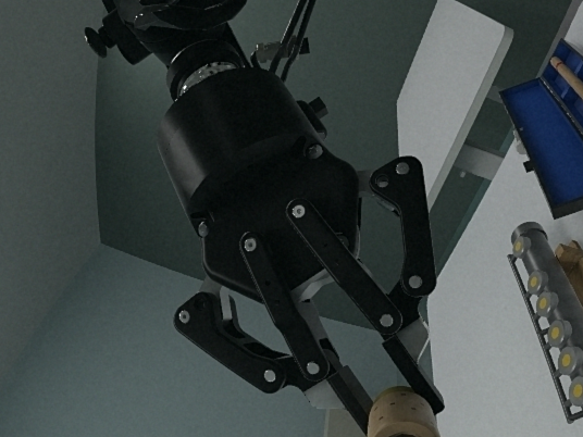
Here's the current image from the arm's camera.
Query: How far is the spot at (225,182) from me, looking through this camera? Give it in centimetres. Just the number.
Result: 17.7
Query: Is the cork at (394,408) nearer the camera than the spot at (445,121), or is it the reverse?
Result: cork at (394,408)
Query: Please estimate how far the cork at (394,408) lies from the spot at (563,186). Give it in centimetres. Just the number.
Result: 29.1
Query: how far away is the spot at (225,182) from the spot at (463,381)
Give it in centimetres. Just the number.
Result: 46.5
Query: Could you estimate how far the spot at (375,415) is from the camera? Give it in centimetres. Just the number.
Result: 13.4
